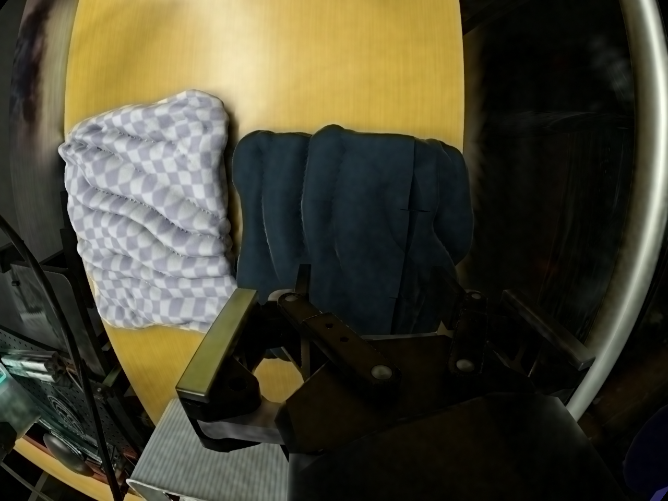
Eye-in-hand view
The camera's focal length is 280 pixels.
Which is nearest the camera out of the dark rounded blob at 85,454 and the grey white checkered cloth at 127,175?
grey white checkered cloth
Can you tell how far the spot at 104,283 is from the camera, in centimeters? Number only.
24.7
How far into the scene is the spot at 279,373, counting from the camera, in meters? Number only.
0.336
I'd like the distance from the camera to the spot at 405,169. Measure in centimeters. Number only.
18.5
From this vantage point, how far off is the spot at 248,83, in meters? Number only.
0.222
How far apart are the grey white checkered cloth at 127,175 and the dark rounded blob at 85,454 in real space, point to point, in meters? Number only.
0.762
